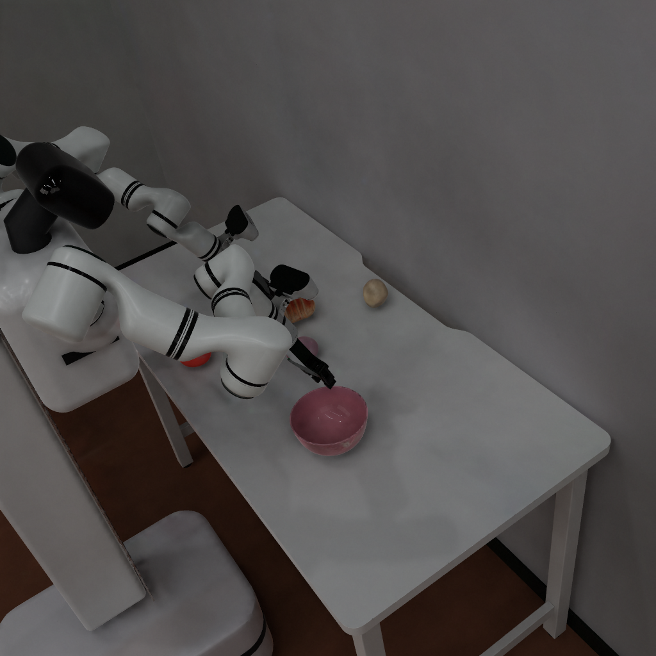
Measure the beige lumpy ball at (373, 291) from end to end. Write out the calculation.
Real size ≈ 6.2 cm
Edges: (368, 280), (380, 304)
Apparent size = √((380 - 368)² + (304 - 280)²) = 27 px
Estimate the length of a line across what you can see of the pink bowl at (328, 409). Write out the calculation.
Real size ≈ 14.8 cm
Edges: (289, 420), (367, 420)
Apparent size = 367 - 289 = 78 px
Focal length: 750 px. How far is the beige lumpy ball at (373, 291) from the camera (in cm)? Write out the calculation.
Depth = focal length · real size / apparent size = 750 · 6.2 / 27 = 172.2 cm
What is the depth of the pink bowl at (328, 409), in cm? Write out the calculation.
Depth = focal length · real size / apparent size = 750 · 14.8 / 78 = 142.3 cm
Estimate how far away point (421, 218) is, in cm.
159.4
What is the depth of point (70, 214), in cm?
109.7
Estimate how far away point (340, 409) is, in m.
1.49
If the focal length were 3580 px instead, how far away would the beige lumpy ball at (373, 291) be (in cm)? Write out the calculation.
Depth = focal length · real size / apparent size = 3580 · 6.2 / 27 = 822.1 cm
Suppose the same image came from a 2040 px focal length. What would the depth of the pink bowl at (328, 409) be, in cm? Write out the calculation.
Depth = focal length · real size / apparent size = 2040 · 14.8 / 78 = 387.1 cm
